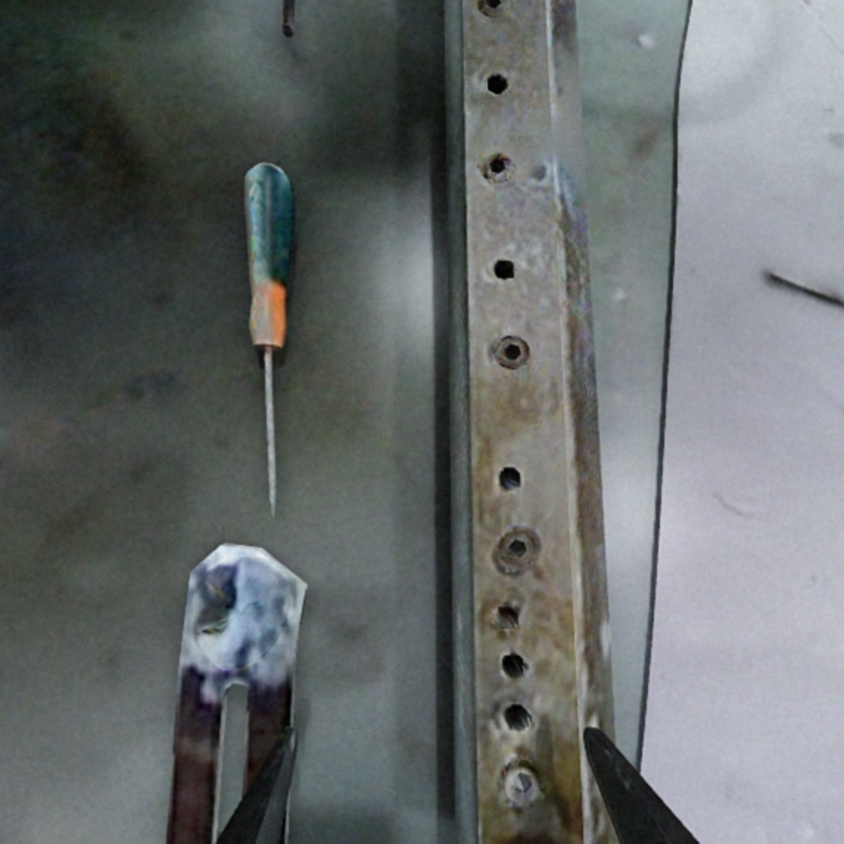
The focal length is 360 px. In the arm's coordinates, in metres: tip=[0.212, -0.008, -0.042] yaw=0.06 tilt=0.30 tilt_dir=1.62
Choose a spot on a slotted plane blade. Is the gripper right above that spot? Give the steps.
Slotted plane blade: pixel (223, 651)
Going straight down, the gripper lands at: (423, 617)
Error right in the image ≈ -0.073 m
Error up in the image ≈ -0.007 m
Image right, in the arm's axes = (cos(yaw), sin(yaw)) = (cos(0.06), sin(0.06)) = (0.998, 0.060)
Image up, in the arm's axes = (-sin(yaw), cos(yaw)) = (-0.060, 0.998)
Move = error right * image right + error up * image up = -0.073 * (0.998, 0.060) + (-0.007) * (-0.060, 0.998) = (-0.072, -0.011) m
Target = tip + move = (0.212, -0.008) + (-0.072, -0.011) = (0.140, -0.019) m
Length of the move = sqrt((-0.072)^2 + (-0.011)^2) = 0.073 m
Lined up (within 0.02 m)? 0.073 >= 0.02, so no
